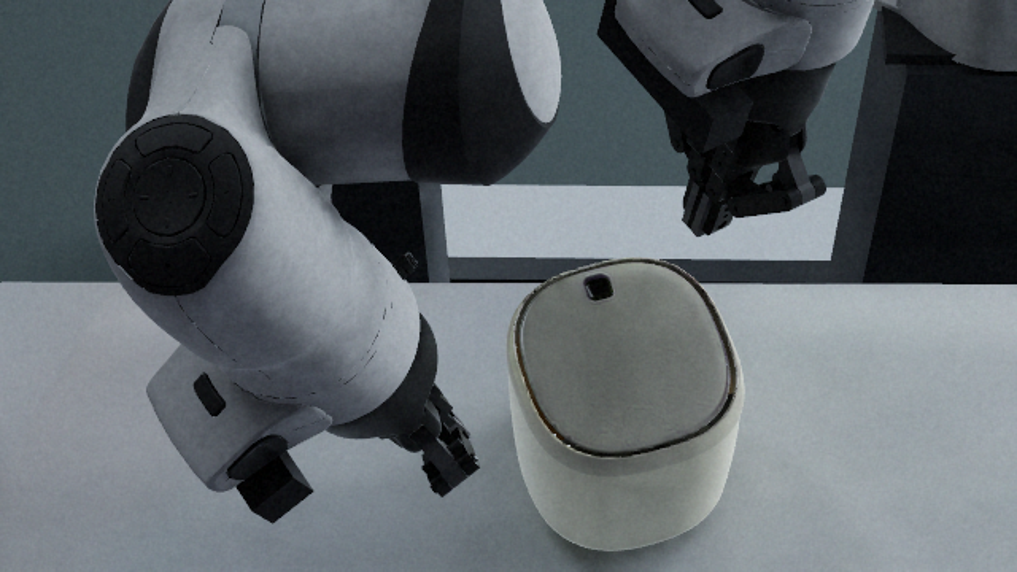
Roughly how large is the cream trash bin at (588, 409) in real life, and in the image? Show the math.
Real size ≈ 17.3 cm
Edge pixels: (607, 260), (648, 544)
Size in pixels = √((648 - 607)² + (544 - 260)²) = 287 px
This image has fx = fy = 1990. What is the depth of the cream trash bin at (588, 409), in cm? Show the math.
Distance = focal length × real size / size in pixels = 1990 × 17.3 / 287 = 120.0 cm
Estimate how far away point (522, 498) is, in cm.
124.0
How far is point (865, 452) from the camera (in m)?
1.25
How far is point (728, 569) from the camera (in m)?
1.21
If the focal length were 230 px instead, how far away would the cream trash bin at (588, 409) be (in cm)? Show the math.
Distance = focal length × real size / size in pixels = 230 × 17.3 / 287 = 13.9 cm
